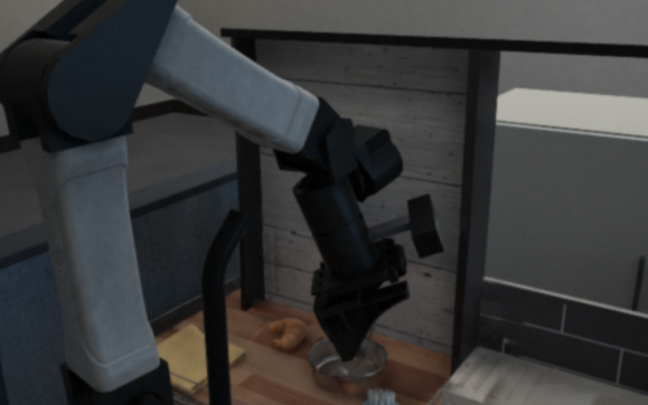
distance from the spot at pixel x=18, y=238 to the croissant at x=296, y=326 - 36.0 cm.
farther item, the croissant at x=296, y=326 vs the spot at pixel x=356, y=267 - The croissant at x=296, y=326.
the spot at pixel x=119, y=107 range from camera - 46.0 cm.
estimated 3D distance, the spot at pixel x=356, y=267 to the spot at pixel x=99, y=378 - 28.2 cm.
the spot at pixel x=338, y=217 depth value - 67.7 cm.
